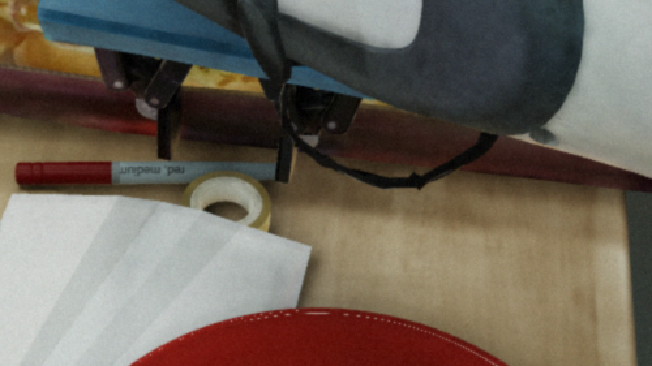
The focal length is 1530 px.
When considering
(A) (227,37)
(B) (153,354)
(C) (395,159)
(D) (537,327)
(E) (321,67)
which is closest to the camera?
(E) (321,67)

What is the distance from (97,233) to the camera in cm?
74.6

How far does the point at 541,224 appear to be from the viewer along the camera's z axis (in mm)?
797

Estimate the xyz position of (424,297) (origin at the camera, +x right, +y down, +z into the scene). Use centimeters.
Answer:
(4.9, 5.7, 75.8)

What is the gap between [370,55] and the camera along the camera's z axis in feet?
1.202

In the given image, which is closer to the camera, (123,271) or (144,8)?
(144,8)

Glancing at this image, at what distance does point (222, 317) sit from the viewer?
731mm

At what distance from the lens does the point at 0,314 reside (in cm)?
72.3

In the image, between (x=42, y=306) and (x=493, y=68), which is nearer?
(x=493, y=68)

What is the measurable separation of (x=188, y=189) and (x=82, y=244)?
0.064 m

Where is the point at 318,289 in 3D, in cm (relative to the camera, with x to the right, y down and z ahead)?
(-0.4, 5.3, 75.5)

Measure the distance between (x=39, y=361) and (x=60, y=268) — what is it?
0.176ft

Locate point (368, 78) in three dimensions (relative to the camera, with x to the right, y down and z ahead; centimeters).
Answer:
(1.0, -2.5, 37.2)

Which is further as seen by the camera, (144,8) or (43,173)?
(43,173)

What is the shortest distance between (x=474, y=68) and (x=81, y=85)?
467 millimetres

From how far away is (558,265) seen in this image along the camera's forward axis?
77.9 centimetres

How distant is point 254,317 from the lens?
70.8 cm

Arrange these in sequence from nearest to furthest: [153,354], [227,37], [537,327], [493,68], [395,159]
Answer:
[493,68] < [227,37] < [153,354] < [537,327] < [395,159]

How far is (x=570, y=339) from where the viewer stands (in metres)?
0.748

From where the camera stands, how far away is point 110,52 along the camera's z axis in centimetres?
71.7

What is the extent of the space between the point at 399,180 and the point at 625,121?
1.026 feet

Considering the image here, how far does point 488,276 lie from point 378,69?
0.417 m
